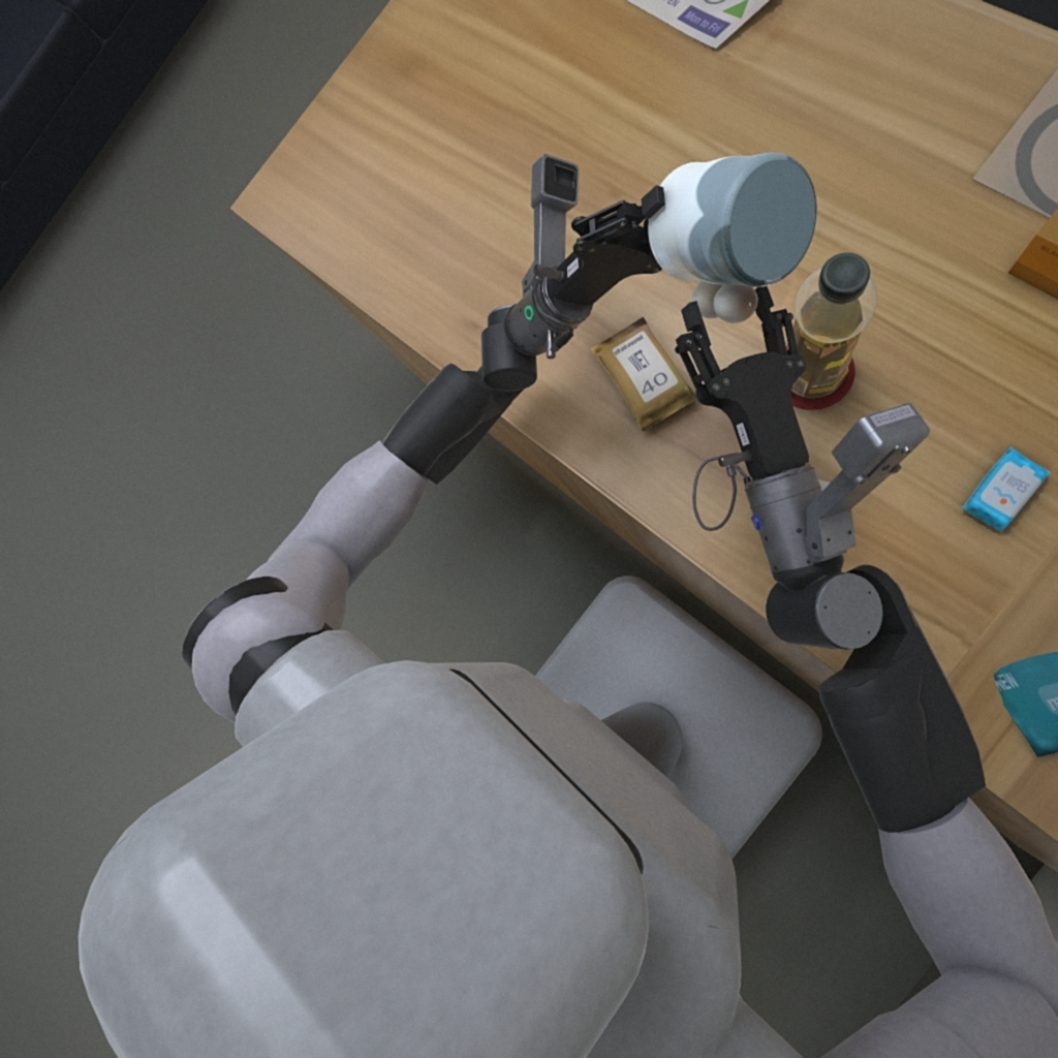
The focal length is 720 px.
**Question:** how far apart the wet wipes packet at (657, 372) and the small light blue pack at (1015, 467)
[A] 39.6 cm [B] 18.1 cm [C] 86.8 cm
**Answer:** [A] 39.6 cm

**Question:** For the wet wipes packet at (657, 372), is its width over 4.9 cm?
[A] Yes [B] No
**Answer:** [A] Yes

**Question:** How long is the wet wipes packet at (657, 372) from one end to the other?
[A] 26.8 cm [B] 12.7 cm [C] 119.8 cm [D] 56.7 cm
**Answer:** [B] 12.7 cm

